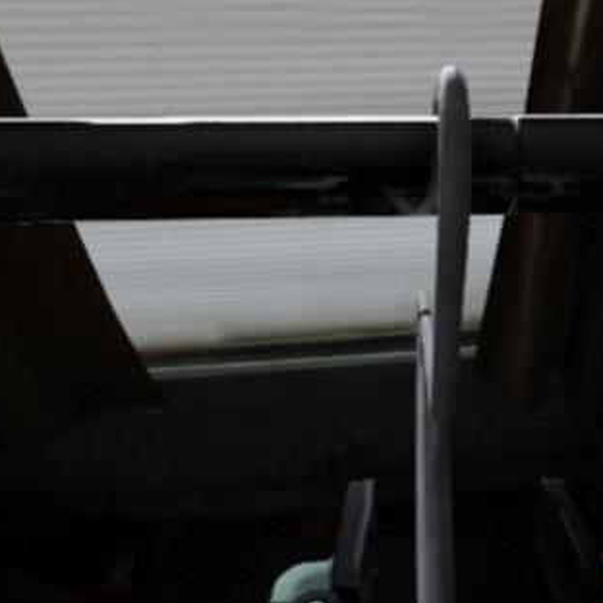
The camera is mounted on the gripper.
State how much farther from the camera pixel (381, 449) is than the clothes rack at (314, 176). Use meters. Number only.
1.54

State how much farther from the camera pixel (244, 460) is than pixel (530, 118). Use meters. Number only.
1.61

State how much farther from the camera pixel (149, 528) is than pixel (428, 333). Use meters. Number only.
1.68

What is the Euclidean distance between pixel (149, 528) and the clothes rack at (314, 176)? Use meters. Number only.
2.02

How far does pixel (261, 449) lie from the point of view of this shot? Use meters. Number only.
1.67

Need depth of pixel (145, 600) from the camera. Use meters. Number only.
1.72

